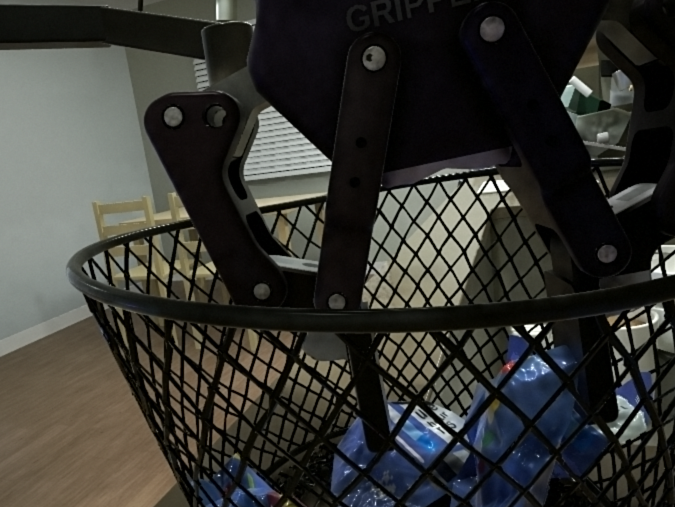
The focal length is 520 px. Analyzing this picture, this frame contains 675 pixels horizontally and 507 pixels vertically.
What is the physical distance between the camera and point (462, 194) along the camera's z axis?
3.722 feet

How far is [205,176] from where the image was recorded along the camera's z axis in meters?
0.13

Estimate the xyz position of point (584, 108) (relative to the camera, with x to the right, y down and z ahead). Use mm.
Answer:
(550, -324, 1225)

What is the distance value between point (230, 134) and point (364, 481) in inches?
5.29

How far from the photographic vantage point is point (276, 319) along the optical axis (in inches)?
2.76

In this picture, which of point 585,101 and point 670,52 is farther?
point 585,101

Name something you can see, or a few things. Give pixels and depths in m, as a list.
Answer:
- black mesh basket [289,320]: 0.070 m

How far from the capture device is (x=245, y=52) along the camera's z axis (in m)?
0.37

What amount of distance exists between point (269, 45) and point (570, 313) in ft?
0.30

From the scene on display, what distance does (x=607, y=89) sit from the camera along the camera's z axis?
1.56 metres

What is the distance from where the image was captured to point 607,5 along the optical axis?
0.402 feet

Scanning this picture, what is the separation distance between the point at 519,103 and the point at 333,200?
0.04 meters

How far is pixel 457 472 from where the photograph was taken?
0.629ft

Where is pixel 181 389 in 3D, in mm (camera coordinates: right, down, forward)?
(-27, 24, 89)

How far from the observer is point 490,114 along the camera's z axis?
12.4 centimetres

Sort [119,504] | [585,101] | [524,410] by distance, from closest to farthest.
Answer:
[524,410]
[585,101]
[119,504]

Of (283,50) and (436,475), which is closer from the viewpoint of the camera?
(283,50)

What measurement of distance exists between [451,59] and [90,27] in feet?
1.19
